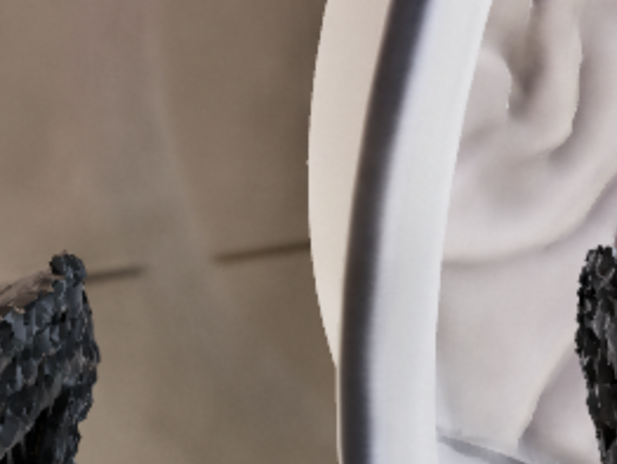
the surface at <76, 95> z-depth = 25 cm
deeper of the surface at <335, 462> and the surface at <163, 116> = the surface at <335, 462>
the surface at <227, 283> depth estimate = 29 cm
sensor-to-surface at <363, 264> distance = 16 cm
the surface at <180, 380> camera range = 29 cm
camera range to the surface at <166, 156> = 27 cm
